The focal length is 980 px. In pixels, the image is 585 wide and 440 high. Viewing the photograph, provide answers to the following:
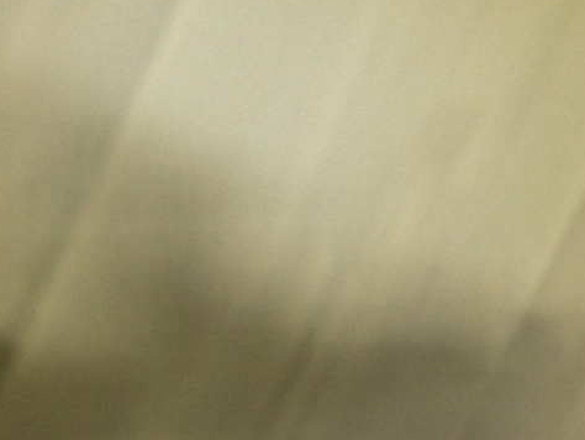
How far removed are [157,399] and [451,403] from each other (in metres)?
0.058

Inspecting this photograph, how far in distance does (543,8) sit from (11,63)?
0.322ft

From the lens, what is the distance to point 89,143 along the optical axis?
0.585 ft

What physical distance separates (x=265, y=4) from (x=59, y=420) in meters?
0.086

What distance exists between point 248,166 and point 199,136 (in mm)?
11

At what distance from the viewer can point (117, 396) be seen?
0.186 meters

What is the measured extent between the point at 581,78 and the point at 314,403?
0.269ft

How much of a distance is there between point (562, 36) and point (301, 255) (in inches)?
2.56

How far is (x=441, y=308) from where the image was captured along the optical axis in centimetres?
19.1

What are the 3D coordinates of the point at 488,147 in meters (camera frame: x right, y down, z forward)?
(0.038, -0.014, 0.187)

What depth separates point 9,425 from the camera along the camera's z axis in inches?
7.27

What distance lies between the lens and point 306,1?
0.586 ft

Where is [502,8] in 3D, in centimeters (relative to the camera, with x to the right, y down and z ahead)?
(4.0, -4.0, 18.3)

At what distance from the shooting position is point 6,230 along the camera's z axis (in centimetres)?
17.9

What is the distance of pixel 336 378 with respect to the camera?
191mm

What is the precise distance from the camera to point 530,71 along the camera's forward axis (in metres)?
0.186

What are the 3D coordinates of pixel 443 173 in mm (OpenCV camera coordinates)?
(29, -9, 187)

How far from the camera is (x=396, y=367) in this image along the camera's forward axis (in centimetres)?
19.2

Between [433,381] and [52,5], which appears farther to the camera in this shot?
[433,381]
